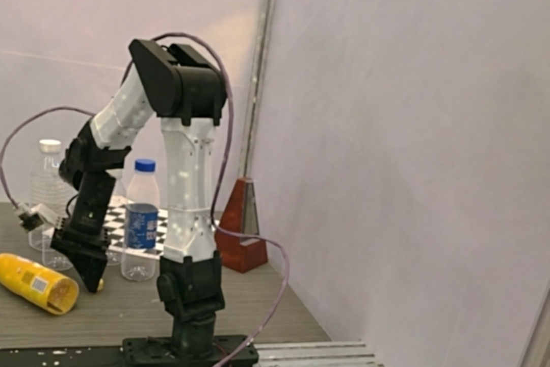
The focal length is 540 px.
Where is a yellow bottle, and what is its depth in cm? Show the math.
Location: (41, 282)
Edge pixels: (21, 295), (37, 263)
Size in pixels = √((37 - 21)² + (295 - 263)²) = 36 px
Actual size ≈ 6.0 cm
Depth = focal length · actual size / size in pixels = 540 · 6.0 / 36 = 90.0 cm
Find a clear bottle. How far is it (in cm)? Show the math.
Location: (141, 184)
Edge pixels: (137, 280), (144, 170)
Size in pixels = √((144 - 137)² + (280 - 170)²) = 110 px
Actual size ≈ 21.4 cm
Depth = focal length · actual size / size in pixels = 540 · 21.4 / 110 = 105.1 cm
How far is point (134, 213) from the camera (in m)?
1.009
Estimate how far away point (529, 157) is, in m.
0.611
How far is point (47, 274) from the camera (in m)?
0.895
